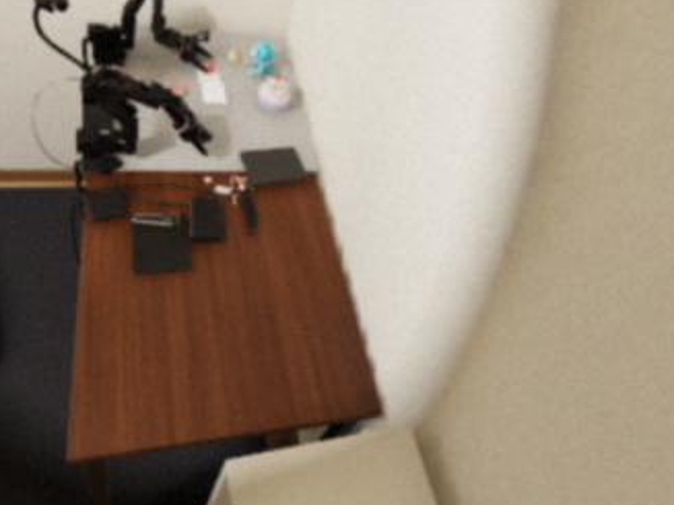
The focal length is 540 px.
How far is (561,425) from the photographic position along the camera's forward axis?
2.159ft

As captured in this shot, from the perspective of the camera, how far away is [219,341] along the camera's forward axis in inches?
41.80

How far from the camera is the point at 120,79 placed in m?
1.09

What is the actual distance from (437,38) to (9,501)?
150.3 centimetres

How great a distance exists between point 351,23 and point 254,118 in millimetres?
391

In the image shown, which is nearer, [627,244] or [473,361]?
[627,244]

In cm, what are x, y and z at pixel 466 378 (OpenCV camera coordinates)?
(19.1, 17.9, 83.4)

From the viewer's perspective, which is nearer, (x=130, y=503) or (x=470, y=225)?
(x=470, y=225)

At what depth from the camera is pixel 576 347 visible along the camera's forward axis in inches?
24.73

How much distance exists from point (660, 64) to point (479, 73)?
0.956 feet

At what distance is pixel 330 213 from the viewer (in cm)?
136.6

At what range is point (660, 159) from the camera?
511mm

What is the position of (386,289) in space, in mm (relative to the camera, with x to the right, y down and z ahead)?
(96, 66, 1079)

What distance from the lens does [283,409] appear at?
3.360 feet

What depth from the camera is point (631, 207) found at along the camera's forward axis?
0.55 meters

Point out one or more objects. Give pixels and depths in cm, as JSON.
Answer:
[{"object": "thin black rectangular slab", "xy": [149, 254], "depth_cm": 111.3}]

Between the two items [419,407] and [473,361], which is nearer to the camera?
[473,361]

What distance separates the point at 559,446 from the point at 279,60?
1.34m
